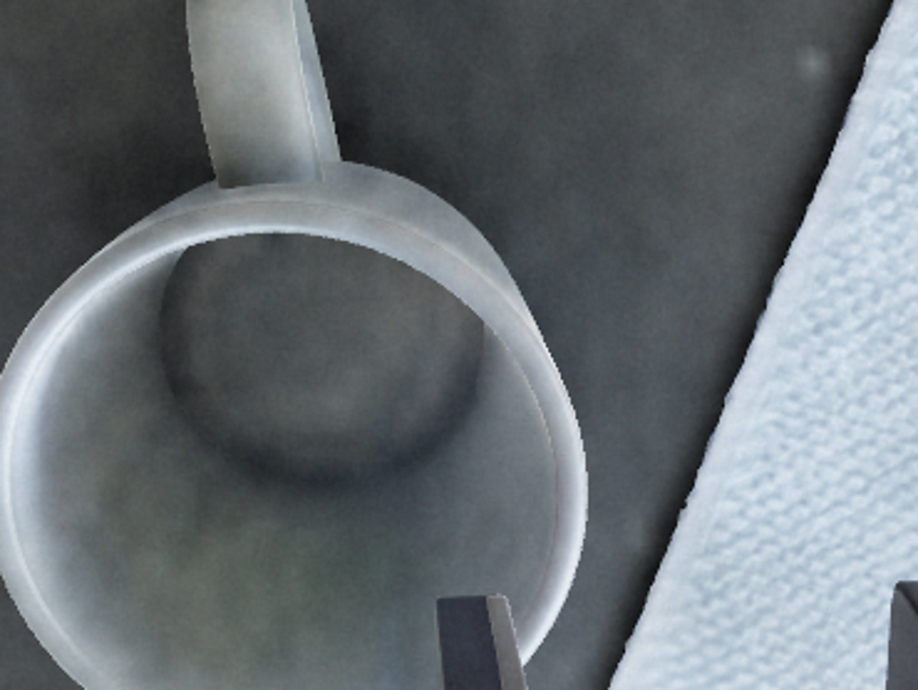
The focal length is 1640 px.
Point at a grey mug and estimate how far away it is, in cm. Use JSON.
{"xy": [306, 390], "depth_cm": 34.1}
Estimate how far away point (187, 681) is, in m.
0.265
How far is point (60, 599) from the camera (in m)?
0.253
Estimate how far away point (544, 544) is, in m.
0.254
